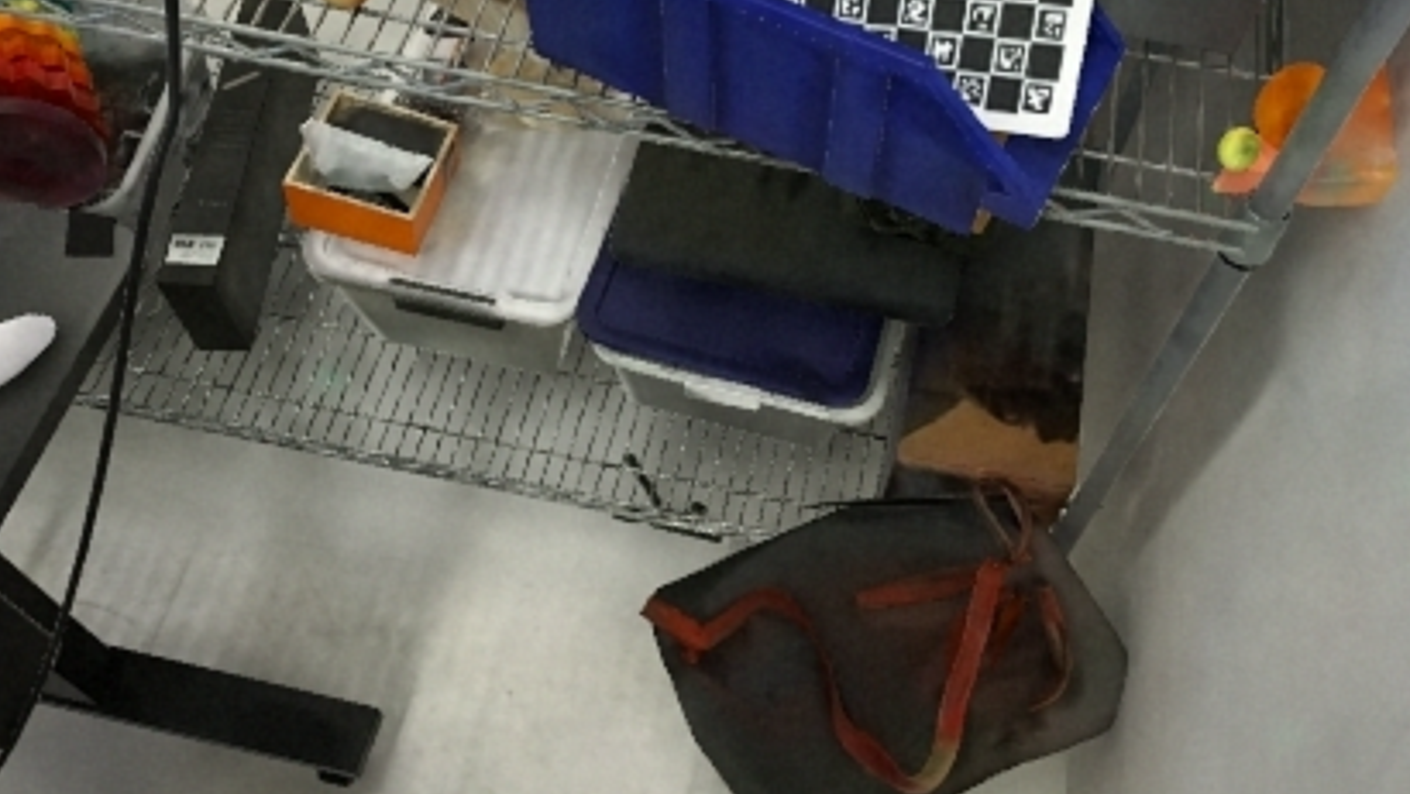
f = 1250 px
- What's the actual width of the orange box at pixel (335, 211)? Reply in plain English.
- 0.5 feet wide.
- How far is the blue-lidded bin at pixel (744, 362) located from the white bin at pixel (545, 218)? Reply in plain English.
- About 0.9 feet.
- Length of the straight line joining the dark grey bag at pixel (785, 689) and the blue plastic bin at pixel (885, 128)? Reply in plain English.
- About 2.1 feet apart.
